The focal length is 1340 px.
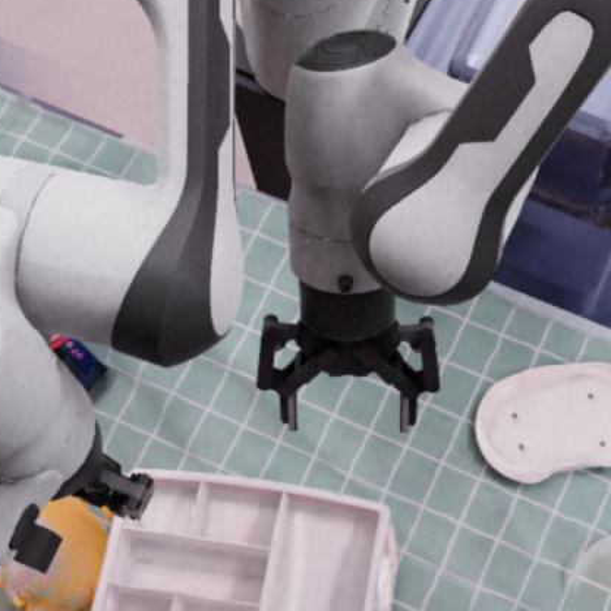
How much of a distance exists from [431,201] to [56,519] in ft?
1.787

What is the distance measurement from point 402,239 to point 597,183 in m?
0.675

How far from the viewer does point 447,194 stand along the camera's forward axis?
82.1cm

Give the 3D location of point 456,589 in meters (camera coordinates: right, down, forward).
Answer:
(0.141, 0.266, 1.233)

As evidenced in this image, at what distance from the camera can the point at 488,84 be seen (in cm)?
78.8

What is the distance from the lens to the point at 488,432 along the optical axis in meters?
1.282

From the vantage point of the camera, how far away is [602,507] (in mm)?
1248

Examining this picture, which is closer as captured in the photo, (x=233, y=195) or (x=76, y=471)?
(x=233, y=195)

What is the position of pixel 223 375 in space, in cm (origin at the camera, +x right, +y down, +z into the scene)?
(-8.1, 7.0, 132.8)

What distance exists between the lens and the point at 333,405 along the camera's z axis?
1.309 meters

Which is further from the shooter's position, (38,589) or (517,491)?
(517,491)

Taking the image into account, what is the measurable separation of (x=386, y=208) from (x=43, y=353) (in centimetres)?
23.2

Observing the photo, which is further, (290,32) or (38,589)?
(290,32)

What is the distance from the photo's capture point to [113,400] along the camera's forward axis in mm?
1333

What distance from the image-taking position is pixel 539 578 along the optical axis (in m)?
1.229

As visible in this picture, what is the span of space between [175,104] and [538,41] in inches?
8.25

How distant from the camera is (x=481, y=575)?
1236mm

